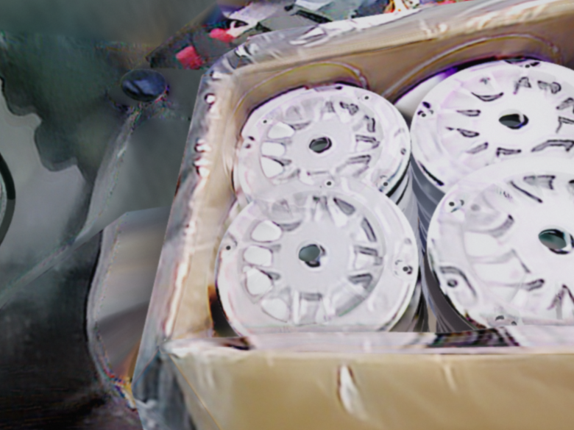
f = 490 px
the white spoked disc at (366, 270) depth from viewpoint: 12.5 inches.
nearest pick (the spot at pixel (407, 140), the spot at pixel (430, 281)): The spot at pixel (430, 281).
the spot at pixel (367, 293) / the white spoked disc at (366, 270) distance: 0.7 inches.
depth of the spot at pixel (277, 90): 17.3 inches.
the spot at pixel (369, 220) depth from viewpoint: 13.3 inches.
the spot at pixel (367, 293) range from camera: 12.0 inches.
